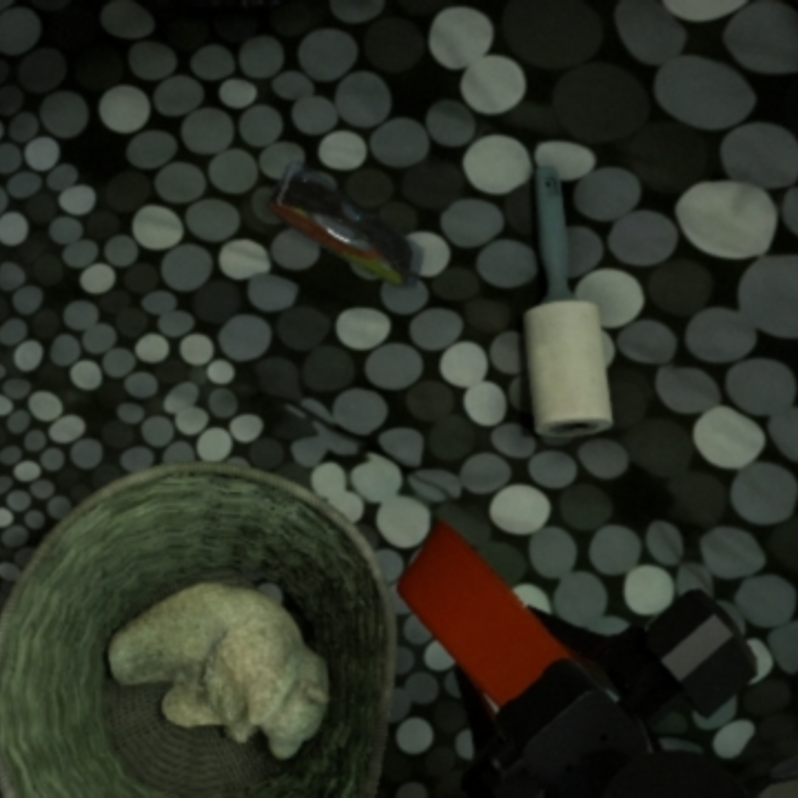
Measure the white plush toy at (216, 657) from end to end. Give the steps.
Actual size ≈ 17.5 cm
Opposite edges: (124, 625), (330, 697)
Size in pixels = √((330 − 124)² + (697 − 625)²) = 218 px
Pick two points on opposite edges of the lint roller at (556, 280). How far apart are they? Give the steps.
Actual size ≈ 23.7 cm
Opposite edges: (543, 166), (575, 436)
Size in pixels = √((575 − 543)² + (436 − 166)²) = 272 px
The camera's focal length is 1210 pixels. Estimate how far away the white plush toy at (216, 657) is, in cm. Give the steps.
Distance = focal length × actual size / size in pixels = 1210 × 17.5 / 218 = 97.1 cm
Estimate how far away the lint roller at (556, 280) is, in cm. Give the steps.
Distance = focal length × actual size / size in pixels = 1210 × 23.7 / 272 = 105.4 cm
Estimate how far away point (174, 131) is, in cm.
108.1
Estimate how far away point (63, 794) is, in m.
0.800
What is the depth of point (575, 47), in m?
1.067
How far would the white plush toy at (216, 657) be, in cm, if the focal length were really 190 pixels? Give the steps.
Distance = focal length × actual size / size in pixels = 190 × 17.5 / 218 = 15.3 cm
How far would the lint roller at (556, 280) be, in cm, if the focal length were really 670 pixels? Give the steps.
Distance = focal length × actual size / size in pixels = 670 × 23.7 / 272 = 58.4 cm
